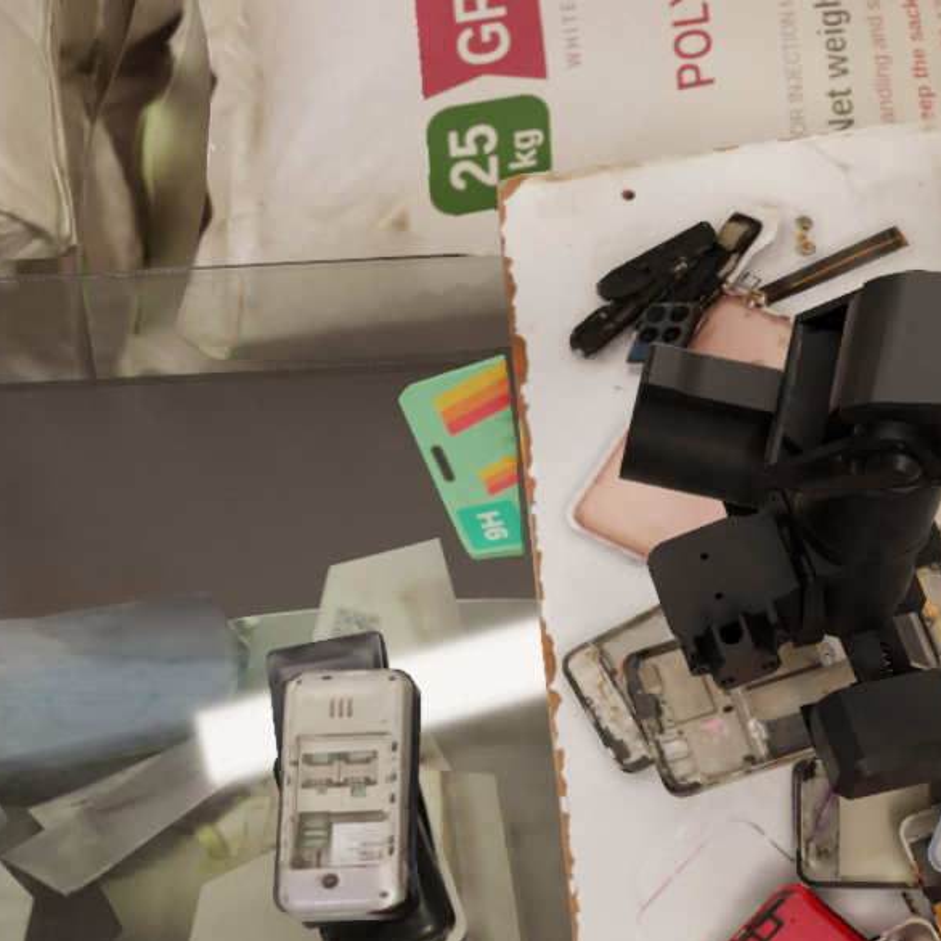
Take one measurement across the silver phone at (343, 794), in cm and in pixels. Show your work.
True size ≈ 6.5 cm
Endpoints: (279, 792), (417, 797)
Size in the image = √((417 − 279)² + (797 − 792)²) = 138 px
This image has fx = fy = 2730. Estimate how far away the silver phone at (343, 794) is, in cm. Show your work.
Distance from the camera = focal length × true size / size in the image = 2730 × 6.5 / 138 = 128.6 cm
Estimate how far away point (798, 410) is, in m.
1.059
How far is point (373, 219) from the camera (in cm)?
196.3
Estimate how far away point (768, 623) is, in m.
1.139
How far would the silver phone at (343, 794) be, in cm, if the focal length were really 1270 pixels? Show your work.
Distance from the camera = focal length × true size / size in the image = 1270 × 6.5 / 138 = 59.8 cm
